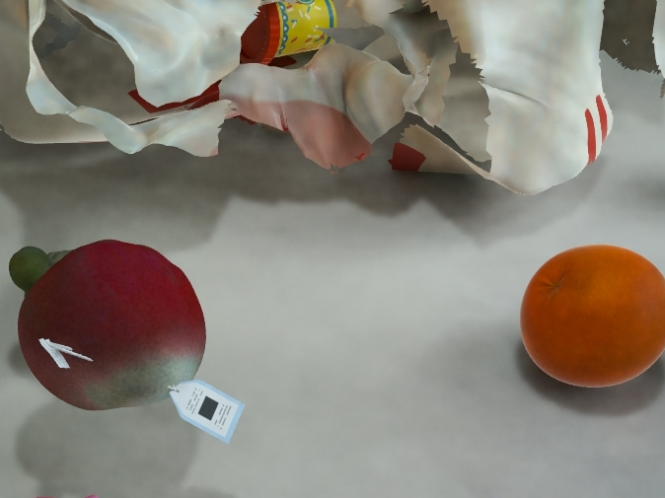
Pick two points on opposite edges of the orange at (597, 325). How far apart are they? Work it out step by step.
Physical span ≈ 7.1 cm
Edges: (597, 244), (597, 387)
Apparent span = 387 - 244 = 143 px
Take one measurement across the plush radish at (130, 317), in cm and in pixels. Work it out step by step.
Physical span ≈ 7.7 cm
Edges: (109, 409), (147, 246)
Apparent span = √((147 - 109)² + (409 - 246)²) = 167 px
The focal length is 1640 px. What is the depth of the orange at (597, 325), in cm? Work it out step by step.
Distance from the camera = focal length · physical span / apparent span = 1640 · 7.1 / 143 = 81.4 cm
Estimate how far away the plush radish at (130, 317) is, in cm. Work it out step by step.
Distance from the camera = focal length · physical span / apparent span = 1640 · 7.7 / 167 = 75.6 cm
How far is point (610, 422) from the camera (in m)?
0.821
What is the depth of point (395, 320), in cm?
87.1
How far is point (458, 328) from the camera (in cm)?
86.9
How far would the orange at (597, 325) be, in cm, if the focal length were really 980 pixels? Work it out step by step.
Distance from the camera = focal length · physical span / apparent span = 980 · 7.1 / 143 = 48.7 cm
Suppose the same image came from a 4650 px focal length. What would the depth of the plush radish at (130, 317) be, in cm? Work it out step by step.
Distance from the camera = focal length · physical span / apparent span = 4650 · 7.7 / 167 = 214.4 cm
